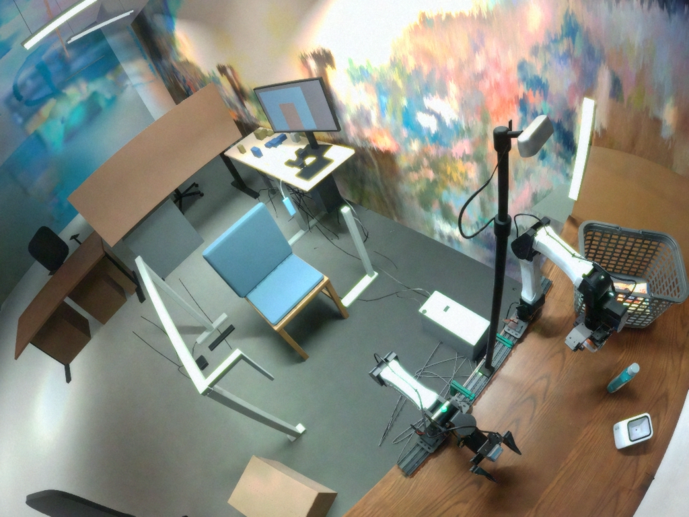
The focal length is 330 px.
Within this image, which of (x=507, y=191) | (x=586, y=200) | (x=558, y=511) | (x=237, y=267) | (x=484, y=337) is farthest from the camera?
(x=237, y=267)

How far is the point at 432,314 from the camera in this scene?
1795 millimetres

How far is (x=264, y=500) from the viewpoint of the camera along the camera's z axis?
130.6 centimetres

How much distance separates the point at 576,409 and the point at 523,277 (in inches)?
19.71

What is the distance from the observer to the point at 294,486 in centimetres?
132.8

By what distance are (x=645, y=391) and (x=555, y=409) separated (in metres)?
0.375

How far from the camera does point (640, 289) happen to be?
0.920 metres

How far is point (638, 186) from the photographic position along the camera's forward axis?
2.996 ft

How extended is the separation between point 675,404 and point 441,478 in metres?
0.903

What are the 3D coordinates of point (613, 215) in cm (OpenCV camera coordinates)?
(116.0, -18.4, 109.1)

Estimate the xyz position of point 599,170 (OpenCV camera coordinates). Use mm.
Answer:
(1046, -361, 1046)

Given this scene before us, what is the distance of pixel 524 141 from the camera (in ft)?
1.158

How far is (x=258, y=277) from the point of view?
1.949 m

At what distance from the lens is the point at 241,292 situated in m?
1.907

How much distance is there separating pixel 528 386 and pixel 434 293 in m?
0.955

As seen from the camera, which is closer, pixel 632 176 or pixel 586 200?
pixel 632 176

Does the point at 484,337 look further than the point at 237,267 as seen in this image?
No
